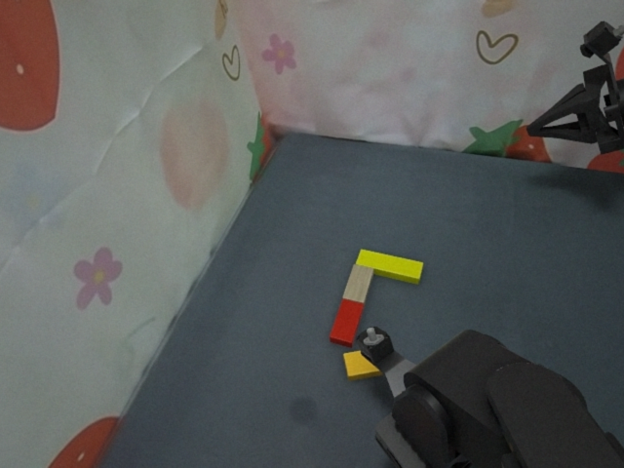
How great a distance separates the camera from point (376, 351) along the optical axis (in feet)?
1.35

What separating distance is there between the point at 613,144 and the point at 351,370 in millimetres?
413

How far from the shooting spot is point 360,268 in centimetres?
62.3

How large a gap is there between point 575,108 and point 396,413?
1.432ft

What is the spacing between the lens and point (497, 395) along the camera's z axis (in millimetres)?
249

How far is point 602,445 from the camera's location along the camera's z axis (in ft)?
0.68

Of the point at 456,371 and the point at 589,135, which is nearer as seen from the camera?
the point at 456,371

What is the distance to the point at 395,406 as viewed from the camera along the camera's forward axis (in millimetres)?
339

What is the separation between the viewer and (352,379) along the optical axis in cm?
52.7

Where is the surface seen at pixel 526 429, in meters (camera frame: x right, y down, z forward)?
(0.112, 0.101, 0.226)

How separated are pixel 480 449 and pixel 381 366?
0.15 meters

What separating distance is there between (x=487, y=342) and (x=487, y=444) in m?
0.07

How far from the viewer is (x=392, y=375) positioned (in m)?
0.40

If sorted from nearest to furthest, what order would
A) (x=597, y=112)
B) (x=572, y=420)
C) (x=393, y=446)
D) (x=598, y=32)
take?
(x=572, y=420) → (x=393, y=446) → (x=598, y=32) → (x=597, y=112)

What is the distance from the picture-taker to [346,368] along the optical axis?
52.6 cm

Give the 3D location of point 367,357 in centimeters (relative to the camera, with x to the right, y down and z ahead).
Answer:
(5.6, 12.2, 42.6)

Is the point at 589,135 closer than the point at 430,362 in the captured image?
No
